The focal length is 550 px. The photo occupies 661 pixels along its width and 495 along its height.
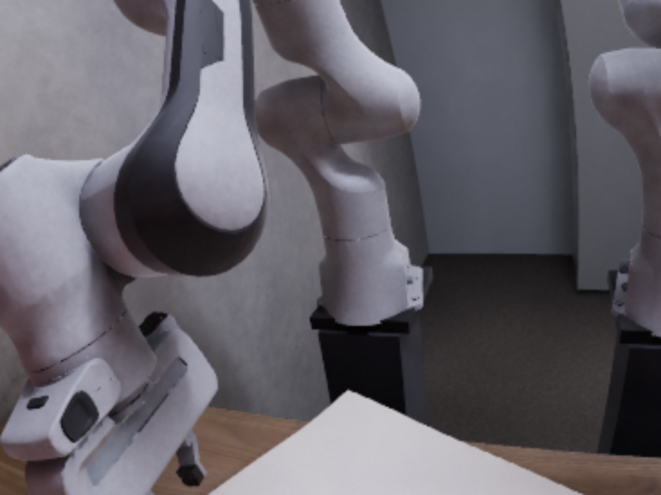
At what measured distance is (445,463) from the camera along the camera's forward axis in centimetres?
54.9

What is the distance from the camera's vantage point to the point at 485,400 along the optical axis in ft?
6.450

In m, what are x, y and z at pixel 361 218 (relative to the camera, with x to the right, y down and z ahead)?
(0.046, -0.043, 0.814)

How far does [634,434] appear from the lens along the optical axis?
29.68 inches

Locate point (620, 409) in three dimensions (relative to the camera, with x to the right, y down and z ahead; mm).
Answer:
(463, 233, 749)

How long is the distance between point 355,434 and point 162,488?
243mm

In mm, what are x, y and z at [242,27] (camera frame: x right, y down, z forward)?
(-58, -159, 367)

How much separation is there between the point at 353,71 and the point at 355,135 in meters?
0.099

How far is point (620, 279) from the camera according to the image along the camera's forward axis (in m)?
0.845

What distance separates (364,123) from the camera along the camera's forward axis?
0.752 metres

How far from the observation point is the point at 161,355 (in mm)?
405

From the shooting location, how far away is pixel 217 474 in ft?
1.979

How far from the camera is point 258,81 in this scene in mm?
1592

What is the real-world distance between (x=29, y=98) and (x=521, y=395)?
187.5cm

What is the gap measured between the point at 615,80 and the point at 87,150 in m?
0.909

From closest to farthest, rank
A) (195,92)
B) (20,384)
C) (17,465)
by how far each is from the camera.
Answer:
(195,92)
(17,465)
(20,384)

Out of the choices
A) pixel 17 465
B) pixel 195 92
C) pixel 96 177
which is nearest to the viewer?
pixel 195 92

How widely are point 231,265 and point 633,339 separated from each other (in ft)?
2.118

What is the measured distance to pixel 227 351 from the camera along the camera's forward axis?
1.380m

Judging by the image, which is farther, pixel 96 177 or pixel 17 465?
pixel 17 465

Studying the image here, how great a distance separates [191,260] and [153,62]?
1020 millimetres

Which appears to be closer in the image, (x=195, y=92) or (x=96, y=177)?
(x=195, y=92)
